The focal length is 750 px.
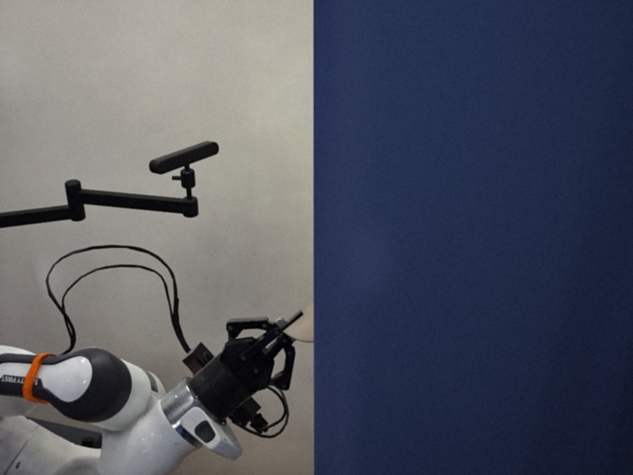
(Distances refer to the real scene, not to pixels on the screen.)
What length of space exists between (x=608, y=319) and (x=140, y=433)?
64.9cm

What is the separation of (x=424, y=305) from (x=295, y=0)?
61.97 inches

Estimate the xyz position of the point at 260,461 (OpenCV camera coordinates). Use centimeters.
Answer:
(-21.3, 84.9, 285.7)

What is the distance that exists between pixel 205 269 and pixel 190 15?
814mm

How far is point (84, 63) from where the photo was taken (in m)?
2.140

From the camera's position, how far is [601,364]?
66.7 centimetres

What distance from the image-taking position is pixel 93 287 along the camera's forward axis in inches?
98.46

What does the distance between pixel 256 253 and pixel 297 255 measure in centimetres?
13.0

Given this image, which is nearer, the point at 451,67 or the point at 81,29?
the point at 451,67

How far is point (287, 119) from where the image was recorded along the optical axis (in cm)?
220.4

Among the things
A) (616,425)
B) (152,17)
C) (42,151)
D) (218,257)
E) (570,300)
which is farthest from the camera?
(218,257)

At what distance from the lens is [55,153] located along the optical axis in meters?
2.275

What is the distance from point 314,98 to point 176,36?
1652 mm

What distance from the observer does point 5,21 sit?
6.856ft

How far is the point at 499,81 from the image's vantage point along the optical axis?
0.548 meters

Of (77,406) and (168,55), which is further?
(168,55)

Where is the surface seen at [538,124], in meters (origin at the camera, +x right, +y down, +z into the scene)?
(0.166, -0.084, 0.562)

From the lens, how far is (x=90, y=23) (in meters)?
2.085

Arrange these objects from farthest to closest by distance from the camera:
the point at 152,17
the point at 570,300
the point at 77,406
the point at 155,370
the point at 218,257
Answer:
the point at 155,370
the point at 218,257
the point at 152,17
the point at 77,406
the point at 570,300

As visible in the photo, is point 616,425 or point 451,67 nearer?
point 451,67

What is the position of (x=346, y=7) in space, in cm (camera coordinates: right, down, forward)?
(2.1, -16.1, 52.5)

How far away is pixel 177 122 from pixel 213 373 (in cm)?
132.7

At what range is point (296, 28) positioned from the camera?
2079mm
